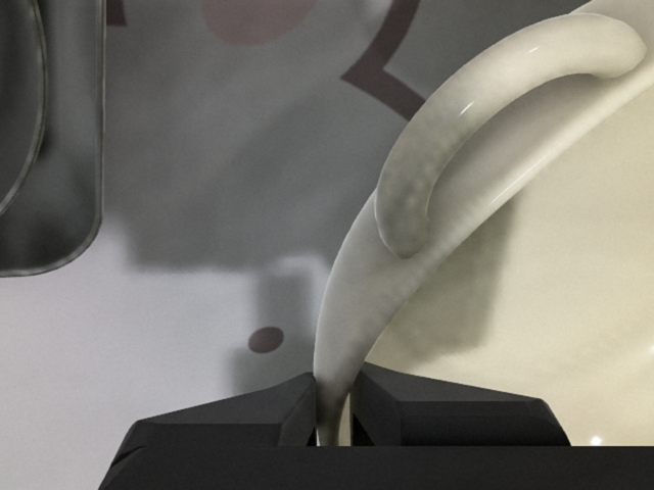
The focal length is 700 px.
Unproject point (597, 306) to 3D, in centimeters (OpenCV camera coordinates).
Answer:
(8.5, 1.9, 22.0)

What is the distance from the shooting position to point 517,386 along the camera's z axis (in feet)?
0.76

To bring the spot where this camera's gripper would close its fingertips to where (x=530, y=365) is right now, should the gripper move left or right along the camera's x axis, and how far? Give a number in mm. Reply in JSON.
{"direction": "right", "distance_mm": 66}

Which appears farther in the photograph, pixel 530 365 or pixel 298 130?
pixel 298 130

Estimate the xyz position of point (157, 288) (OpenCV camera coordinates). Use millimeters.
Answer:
(-66, 17, 274)

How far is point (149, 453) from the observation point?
7.9 cm

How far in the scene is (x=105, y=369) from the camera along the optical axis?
0.29 metres

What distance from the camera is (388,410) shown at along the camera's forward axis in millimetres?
91

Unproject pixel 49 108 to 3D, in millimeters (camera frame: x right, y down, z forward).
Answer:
(-76, -38, 193)

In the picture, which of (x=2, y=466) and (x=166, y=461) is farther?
(x=2, y=466)

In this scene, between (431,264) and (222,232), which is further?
(222,232)

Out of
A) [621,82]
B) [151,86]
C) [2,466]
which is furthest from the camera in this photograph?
[2,466]

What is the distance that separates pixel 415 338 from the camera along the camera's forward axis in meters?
0.20

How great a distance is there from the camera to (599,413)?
236 mm

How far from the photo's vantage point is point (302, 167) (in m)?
0.26

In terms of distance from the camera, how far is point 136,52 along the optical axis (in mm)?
216

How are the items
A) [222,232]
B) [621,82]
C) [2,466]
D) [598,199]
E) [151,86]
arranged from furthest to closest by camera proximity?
[2,466]
[222,232]
[151,86]
[598,199]
[621,82]

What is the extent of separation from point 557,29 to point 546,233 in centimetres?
10.1

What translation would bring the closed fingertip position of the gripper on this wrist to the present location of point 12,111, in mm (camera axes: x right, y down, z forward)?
(-80, -67, 14)

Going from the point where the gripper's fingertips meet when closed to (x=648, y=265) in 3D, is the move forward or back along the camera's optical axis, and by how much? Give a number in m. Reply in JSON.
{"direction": "forward", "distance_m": 0.054}

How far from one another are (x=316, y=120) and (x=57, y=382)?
15.1cm

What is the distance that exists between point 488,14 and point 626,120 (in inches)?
3.59

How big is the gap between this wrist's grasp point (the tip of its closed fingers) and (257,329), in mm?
148

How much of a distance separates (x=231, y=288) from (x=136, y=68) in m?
0.10

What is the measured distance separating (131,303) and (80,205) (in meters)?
0.10

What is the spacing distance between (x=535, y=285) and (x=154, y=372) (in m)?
0.17

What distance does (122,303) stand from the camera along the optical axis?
27.3 cm
